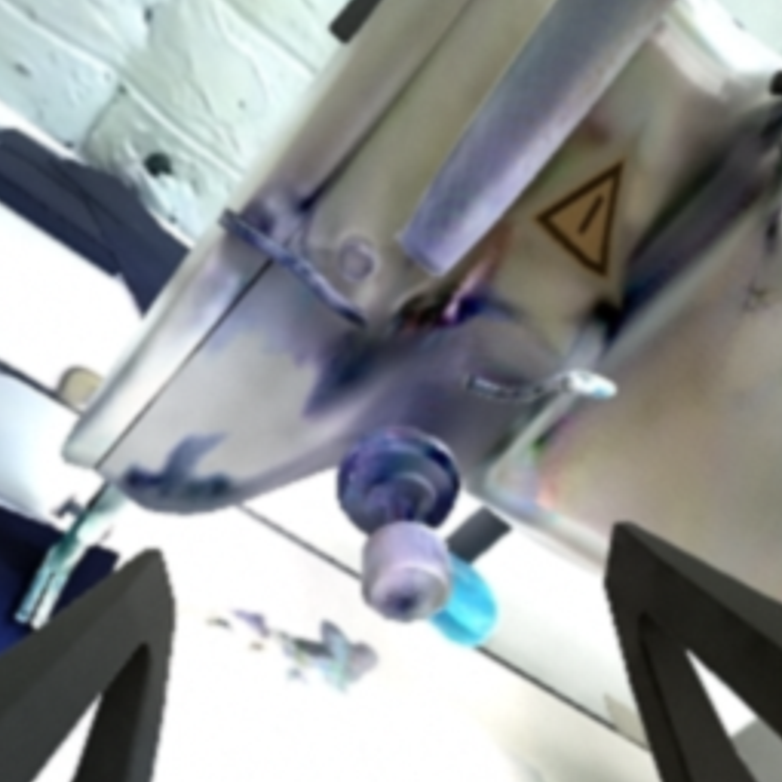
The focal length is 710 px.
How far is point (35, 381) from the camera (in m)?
0.277
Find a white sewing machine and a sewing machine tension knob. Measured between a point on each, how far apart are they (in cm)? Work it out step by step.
White sewing machine: pixel (519, 259), depth ≈ 11.6 cm
Sewing machine tension knob: pixel (409, 571), depth ≈ 11.0 cm
Offset in the image plane ≈ 5.3 cm
Depth offset = 11.6 - 11.0 = 0.6 cm
Distance = √(offset in the image plane² + depth offset²) = √(5.3² + 0.6²) = 5.3 cm
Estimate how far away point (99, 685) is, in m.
0.088
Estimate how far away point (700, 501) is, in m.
0.148
